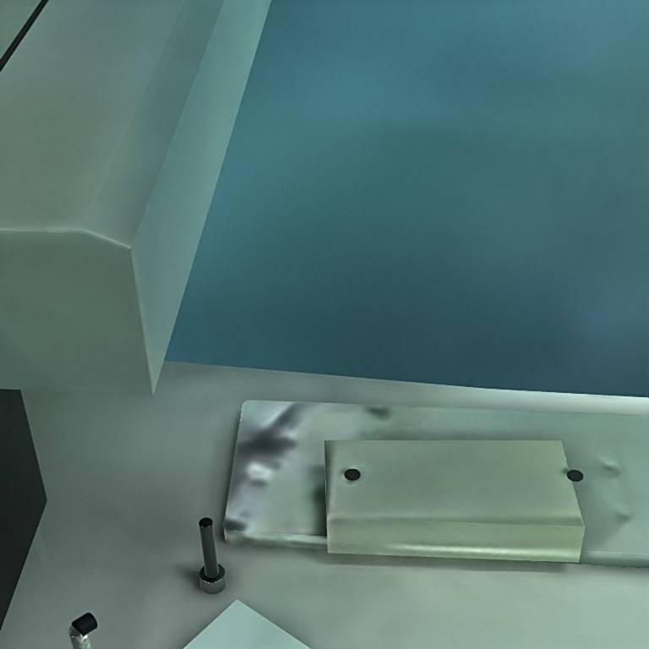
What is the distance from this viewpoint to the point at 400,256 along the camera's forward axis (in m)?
1.18

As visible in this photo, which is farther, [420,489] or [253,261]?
[253,261]

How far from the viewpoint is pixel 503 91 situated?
105.6 centimetres

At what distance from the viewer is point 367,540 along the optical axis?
0.49 metres

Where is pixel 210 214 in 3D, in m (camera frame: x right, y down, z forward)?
(-0.114, -0.111, 1.155)

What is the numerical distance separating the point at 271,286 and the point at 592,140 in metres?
0.36

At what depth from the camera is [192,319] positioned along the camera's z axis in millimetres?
1241

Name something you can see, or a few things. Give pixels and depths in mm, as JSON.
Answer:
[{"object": "small metal screw", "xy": [215, 580], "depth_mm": 487}, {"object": "short block", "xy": [530, 518], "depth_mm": 480}]

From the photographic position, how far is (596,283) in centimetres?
118.7

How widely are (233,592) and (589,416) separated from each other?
0.20 m

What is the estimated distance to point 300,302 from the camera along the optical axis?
122.0 centimetres

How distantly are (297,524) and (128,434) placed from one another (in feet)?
0.36

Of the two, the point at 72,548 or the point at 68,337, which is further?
the point at 72,548

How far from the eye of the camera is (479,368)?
126.6 cm

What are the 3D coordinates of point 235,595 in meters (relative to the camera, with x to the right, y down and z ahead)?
(-0.038, 0.116, 0.492)

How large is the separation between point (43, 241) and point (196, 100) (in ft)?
0.30

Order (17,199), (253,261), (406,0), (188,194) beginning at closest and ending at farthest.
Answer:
(17,199), (188,194), (406,0), (253,261)

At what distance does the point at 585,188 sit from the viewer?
1.12m
